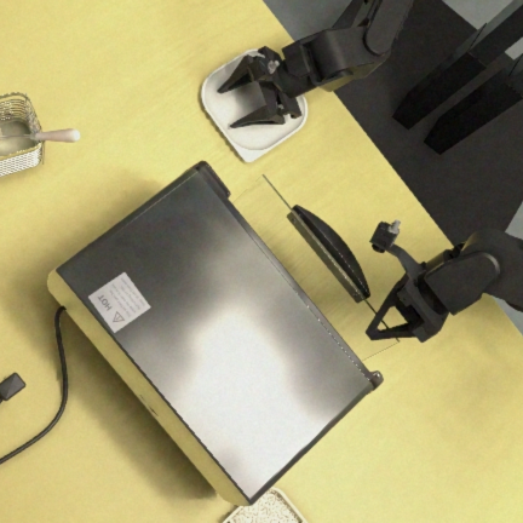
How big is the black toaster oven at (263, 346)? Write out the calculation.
Actual size ≈ 35.0 cm
Opposite edges: (143, 203), (331, 428)
Size in the image = √((331 − 143)² + (428 − 203)²) = 293 px
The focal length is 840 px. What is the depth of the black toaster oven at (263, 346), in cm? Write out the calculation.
Depth = focal length × actual size ÷ size in the image = 840 × 35.0 ÷ 293 = 100.3 cm
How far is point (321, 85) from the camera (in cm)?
118.7
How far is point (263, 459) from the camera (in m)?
0.98
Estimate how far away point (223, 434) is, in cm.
97.0
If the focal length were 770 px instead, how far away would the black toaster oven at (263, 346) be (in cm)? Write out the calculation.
Depth = focal length × actual size ÷ size in the image = 770 × 35.0 ÷ 293 = 92.0 cm
